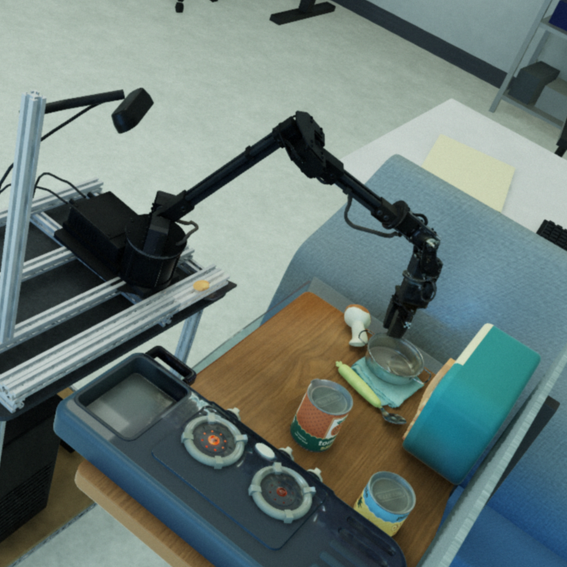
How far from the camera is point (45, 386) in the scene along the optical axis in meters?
1.097

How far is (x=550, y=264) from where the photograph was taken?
1.459 metres

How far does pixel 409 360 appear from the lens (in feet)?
4.414

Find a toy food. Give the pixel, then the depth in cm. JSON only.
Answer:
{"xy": [354, 317], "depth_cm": 135.5}

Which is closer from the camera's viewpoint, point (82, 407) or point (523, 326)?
point (82, 407)

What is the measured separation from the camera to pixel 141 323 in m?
1.227

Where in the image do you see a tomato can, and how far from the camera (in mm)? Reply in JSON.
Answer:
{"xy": [327, 411], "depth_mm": 1098}

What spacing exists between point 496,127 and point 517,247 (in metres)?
0.877

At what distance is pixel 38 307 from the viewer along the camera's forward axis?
4.078 feet

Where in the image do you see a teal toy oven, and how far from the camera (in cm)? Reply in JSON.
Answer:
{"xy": [470, 418], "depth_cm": 109.0}

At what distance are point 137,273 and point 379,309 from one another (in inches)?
17.96

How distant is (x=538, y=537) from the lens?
1409 mm

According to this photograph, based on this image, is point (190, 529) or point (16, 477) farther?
point (16, 477)

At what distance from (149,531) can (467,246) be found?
2.691 ft

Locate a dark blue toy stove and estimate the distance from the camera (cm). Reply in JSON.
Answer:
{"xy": [278, 507], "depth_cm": 98.1}

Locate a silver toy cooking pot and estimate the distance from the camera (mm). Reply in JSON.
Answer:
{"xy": [401, 367], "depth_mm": 1332}

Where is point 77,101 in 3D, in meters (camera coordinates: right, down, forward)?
(-0.251, -0.222, 0.969)

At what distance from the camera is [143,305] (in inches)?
49.93

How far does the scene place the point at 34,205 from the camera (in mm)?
1375

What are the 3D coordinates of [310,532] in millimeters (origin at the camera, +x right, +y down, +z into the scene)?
(33, 303, 973)

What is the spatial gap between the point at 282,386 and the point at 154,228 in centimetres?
30.9

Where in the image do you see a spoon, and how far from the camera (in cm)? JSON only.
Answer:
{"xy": [360, 383], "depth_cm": 125.6}

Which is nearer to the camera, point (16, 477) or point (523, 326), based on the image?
point (16, 477)
